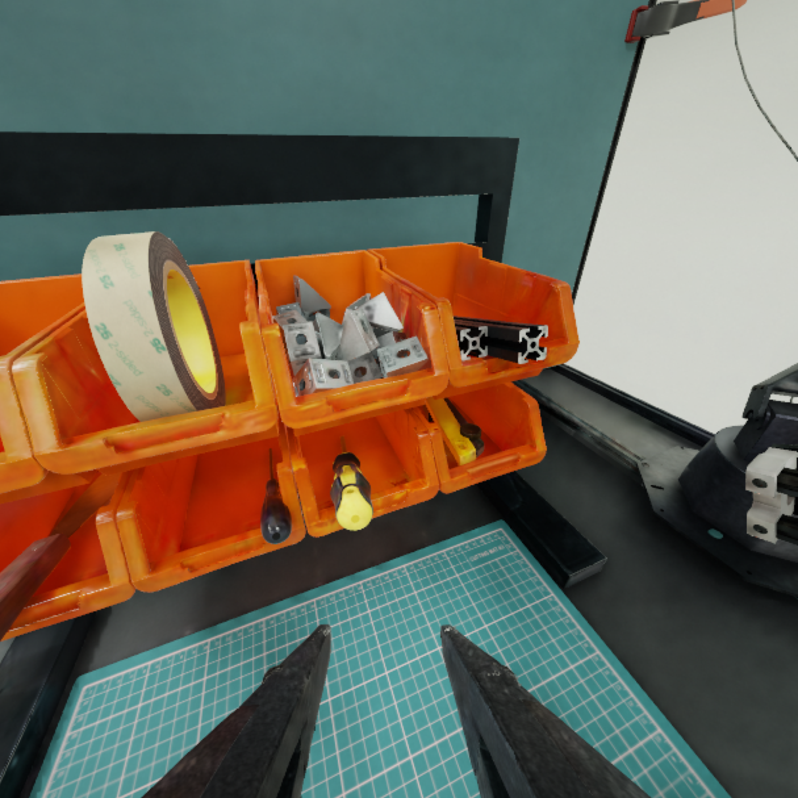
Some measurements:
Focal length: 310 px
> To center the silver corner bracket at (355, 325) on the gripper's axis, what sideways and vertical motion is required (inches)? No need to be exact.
The sideways and vertical offset from the gripper's axis to the silver corner bracket at (355, 325) is 1 inch left and 5 inches up.
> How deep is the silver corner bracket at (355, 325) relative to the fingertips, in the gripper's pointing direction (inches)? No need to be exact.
Measured along the approach axis, the fingertips are short of the silver corner bracket at (355, 325) by 4 inches.
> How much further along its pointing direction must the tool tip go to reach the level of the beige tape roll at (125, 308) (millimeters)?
The forward offset of the beige tape roll at (125, 308) from the gripper's fingertips along the gripper's axis is 46 millimeters.
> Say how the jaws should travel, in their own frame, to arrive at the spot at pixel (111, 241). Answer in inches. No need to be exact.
In the end effector's own frame, reaching the spot at pixel (111, 241) takes a move of 5 inches left, 6 inches up and 3 inches forward.
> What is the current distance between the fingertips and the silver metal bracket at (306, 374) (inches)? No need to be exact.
The distance separating the silver metal bracket at (306, 374) from the fingertips is 5 inches.
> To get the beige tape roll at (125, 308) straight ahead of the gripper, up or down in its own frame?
To aim directly at the beige tape roll at (125, 308), the end effector must shift, in its own frame, up.
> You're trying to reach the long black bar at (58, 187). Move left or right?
From the hand's current position, the long black bar at (58, 187) is to the left.
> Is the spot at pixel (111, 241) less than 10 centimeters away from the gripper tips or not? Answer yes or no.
no
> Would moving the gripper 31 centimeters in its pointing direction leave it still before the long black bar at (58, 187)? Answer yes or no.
no
